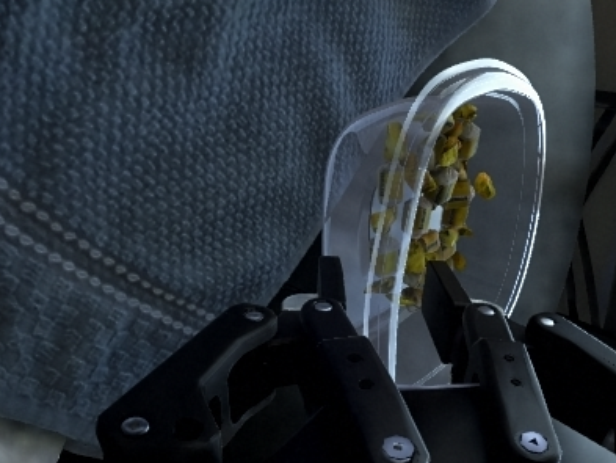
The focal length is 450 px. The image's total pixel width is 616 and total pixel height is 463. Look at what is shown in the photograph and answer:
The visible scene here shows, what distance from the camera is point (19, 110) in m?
0.108

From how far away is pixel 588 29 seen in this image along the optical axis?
0.499m

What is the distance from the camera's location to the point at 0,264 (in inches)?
4.47

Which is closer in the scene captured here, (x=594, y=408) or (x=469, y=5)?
(x=594, y=408)

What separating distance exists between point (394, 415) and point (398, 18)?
19.8 cm

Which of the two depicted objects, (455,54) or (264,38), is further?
(455,54)

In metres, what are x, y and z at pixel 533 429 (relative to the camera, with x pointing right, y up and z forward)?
(0.042, -0.036, 0.071)

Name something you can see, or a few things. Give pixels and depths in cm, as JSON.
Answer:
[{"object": "sweet", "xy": [460, 189], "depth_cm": 26.4}]

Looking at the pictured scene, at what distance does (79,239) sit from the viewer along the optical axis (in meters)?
0.131

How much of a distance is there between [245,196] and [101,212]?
0.185ft

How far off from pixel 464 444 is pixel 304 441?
0.030 meters

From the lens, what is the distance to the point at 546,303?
1.951 ft

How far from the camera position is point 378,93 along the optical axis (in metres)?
0.212

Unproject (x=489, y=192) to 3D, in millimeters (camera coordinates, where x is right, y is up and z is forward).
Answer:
(114, 26, 270)

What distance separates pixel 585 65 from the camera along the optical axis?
0.508 metres

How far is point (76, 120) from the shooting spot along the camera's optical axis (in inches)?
4.74

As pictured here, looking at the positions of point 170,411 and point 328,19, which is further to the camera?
point 328,19
